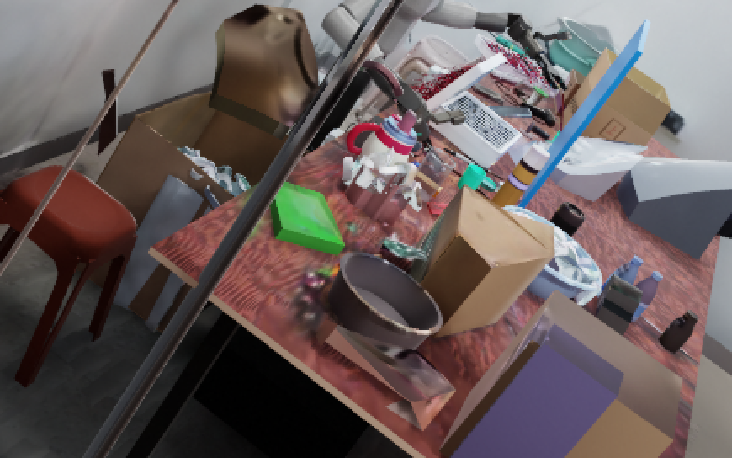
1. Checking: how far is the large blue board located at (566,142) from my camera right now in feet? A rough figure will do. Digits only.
13
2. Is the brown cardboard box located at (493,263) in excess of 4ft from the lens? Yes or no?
Yes.
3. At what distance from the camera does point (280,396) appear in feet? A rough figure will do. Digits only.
11
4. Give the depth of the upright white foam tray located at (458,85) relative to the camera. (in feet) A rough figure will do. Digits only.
13
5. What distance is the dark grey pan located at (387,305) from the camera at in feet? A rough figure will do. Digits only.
9
